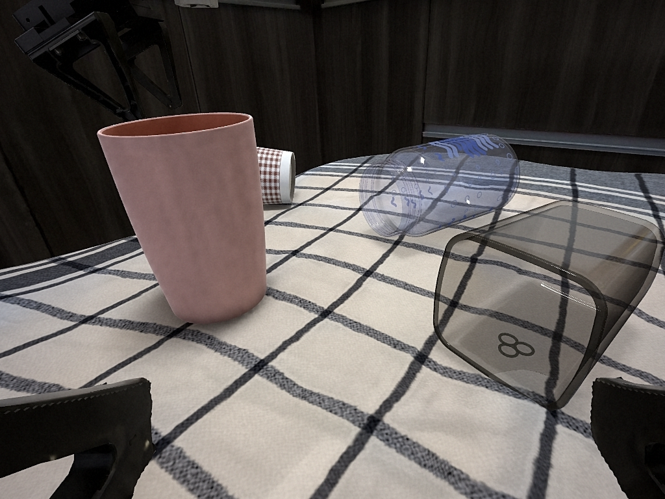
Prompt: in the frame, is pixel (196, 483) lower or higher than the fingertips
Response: lower

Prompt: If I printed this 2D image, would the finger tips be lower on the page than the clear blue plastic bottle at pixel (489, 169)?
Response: yes

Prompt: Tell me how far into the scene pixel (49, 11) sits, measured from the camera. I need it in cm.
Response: 25.6

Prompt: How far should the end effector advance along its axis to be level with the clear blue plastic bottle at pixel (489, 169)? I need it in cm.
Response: 20.4

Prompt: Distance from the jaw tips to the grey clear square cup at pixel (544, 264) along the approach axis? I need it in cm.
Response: 5.4

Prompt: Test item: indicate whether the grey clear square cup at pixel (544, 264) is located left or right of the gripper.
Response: right

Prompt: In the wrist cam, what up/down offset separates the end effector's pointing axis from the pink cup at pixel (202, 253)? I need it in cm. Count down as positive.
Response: -2.1

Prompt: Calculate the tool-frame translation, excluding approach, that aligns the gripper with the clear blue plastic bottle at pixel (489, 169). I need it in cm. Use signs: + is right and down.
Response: (11.1, -7.3)

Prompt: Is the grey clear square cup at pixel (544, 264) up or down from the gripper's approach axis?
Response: up

